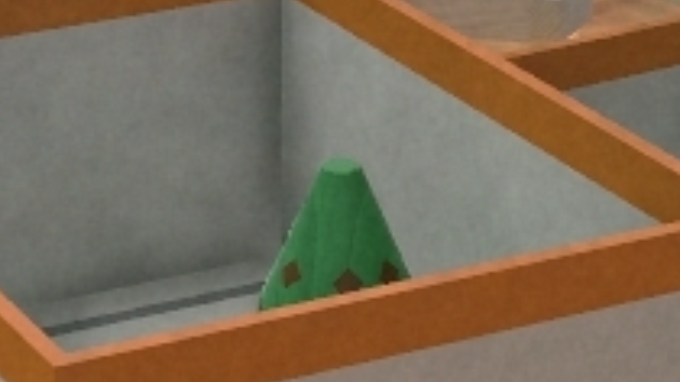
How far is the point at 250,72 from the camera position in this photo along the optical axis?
1.735 ft

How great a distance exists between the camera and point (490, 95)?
469 millimetres

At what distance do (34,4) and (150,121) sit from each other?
3.2cm

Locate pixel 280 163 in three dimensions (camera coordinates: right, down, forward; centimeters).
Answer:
(-1.1, -0.5, 53.8)

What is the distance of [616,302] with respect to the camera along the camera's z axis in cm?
40.6

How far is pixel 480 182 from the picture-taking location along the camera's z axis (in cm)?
47.6

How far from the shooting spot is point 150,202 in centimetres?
52.8

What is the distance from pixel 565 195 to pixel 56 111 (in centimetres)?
10.2

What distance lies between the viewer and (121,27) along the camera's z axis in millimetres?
513

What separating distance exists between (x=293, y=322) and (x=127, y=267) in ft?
0.501

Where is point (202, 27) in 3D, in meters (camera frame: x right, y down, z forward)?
(-0.024, -0.028, 0.521)

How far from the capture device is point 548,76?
564mm

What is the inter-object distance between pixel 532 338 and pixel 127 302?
0.139 metres

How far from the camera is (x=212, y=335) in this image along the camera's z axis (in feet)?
1.232

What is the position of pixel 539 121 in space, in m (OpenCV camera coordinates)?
(0.030, -0.010, 0.457)

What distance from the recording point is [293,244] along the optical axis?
1.522 feet
